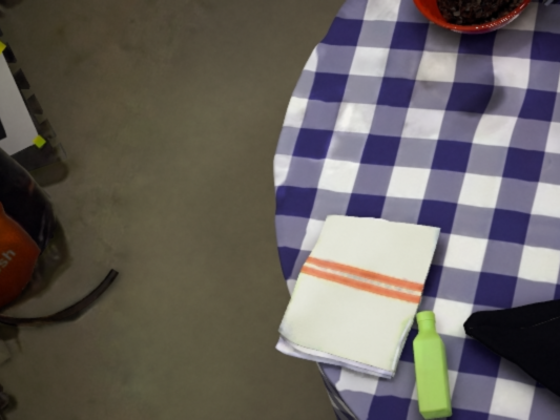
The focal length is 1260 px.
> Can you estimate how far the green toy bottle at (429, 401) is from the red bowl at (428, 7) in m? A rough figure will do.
0.5 m.
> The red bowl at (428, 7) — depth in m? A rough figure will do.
1.6 m.
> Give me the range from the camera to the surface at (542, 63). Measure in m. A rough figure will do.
1.5 m.
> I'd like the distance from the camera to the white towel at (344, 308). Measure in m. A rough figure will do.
1.5 m.
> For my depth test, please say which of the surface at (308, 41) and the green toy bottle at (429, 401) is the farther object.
The surface at (308, 41).
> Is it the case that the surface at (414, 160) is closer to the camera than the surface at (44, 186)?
Yep.
